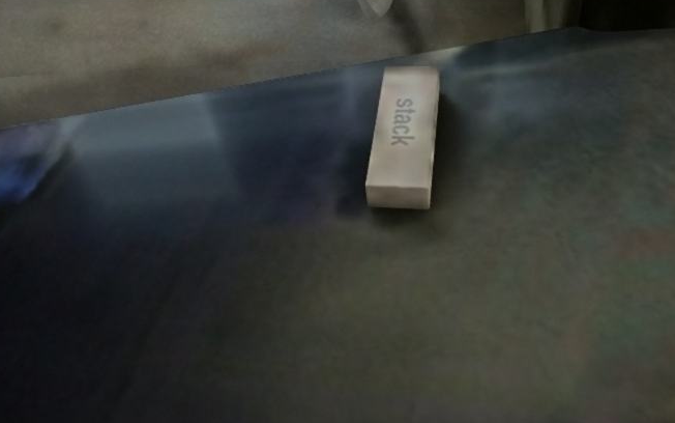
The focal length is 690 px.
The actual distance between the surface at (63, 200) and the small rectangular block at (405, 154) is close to 16 centimeters.
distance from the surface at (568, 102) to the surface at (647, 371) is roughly 13 centimeters
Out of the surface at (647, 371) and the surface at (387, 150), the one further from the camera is the surface at (387, 150).
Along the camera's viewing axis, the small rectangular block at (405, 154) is 29 centimeters out.
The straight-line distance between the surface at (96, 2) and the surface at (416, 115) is 33 centimeters.
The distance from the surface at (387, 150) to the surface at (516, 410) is 12 centimeters.
